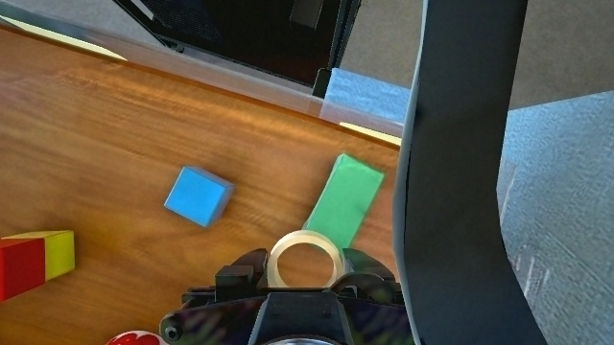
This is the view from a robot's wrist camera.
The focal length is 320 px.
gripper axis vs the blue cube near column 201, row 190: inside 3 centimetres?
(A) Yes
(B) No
(B) No
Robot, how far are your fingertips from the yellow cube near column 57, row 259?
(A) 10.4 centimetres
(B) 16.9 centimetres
(B) 16.9 centimetres
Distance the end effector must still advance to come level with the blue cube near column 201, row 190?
2.3 centimetres.
